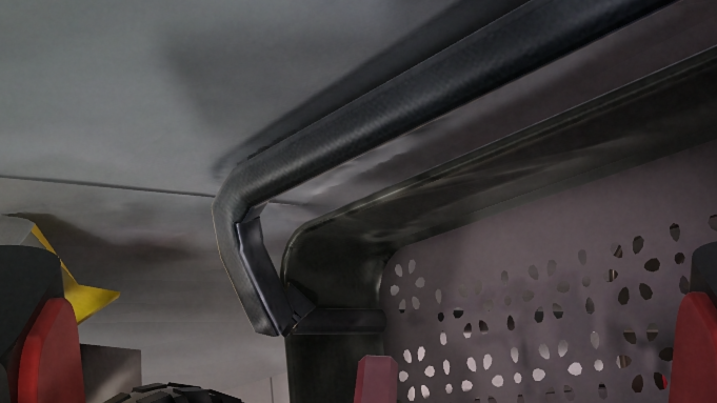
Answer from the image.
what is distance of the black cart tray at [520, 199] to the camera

46.6cm.

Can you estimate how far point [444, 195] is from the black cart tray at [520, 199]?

3.9cm.

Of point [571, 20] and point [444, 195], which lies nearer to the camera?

Point [571, 20].

